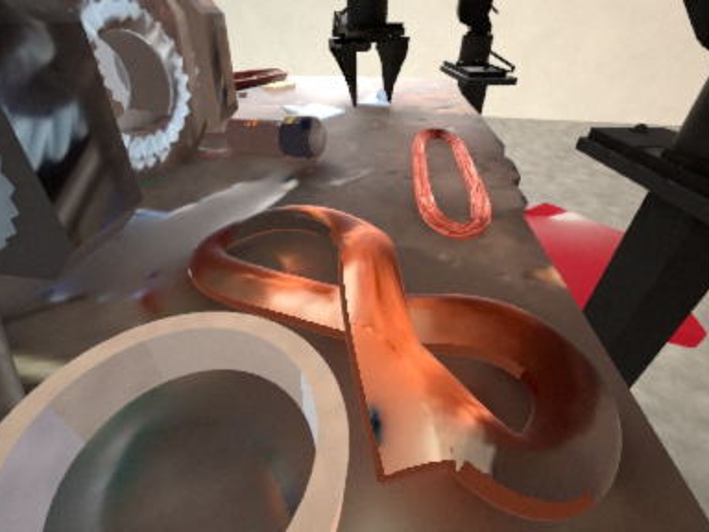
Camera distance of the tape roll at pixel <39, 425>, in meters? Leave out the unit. 0.092
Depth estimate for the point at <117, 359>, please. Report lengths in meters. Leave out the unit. 0.111
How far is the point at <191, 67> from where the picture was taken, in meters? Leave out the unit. 0.304
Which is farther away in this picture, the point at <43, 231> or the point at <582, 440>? point at <43, 231>
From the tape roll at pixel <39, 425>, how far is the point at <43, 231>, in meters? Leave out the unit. 0.106
